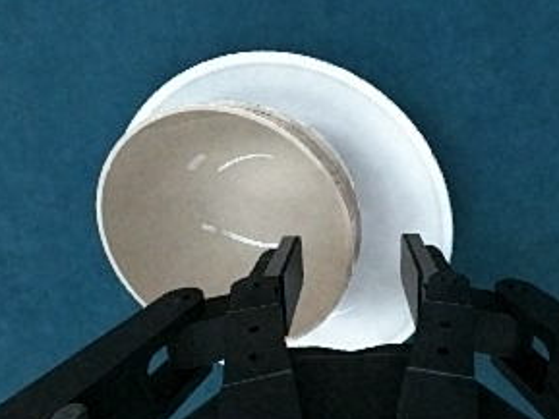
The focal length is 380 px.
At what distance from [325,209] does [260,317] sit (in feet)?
0.416

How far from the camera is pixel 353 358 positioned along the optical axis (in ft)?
0.265

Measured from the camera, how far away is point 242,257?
23.6 centimetres

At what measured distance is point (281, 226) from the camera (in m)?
0.230

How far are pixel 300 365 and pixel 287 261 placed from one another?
0.052 m

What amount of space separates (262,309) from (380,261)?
16.0cm

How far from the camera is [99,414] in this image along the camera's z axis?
88mm

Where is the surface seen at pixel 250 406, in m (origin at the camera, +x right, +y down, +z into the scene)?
(-0.003, 0.030, 0.062)

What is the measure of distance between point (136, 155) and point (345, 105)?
104 mm

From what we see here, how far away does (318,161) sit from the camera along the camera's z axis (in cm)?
14.7

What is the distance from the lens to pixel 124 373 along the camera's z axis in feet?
0.302

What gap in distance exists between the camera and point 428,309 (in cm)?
8.3

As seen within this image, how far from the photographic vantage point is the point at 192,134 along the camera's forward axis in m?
0.199

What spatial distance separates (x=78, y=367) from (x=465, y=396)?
0.078 metres

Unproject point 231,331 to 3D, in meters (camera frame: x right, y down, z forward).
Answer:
(-0.008, 0.025, 0.087)

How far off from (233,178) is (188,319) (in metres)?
0.129

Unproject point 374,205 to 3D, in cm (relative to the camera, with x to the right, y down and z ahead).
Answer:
(6.4, -0.5, 22.8)

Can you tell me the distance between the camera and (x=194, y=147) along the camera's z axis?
210 millimetres
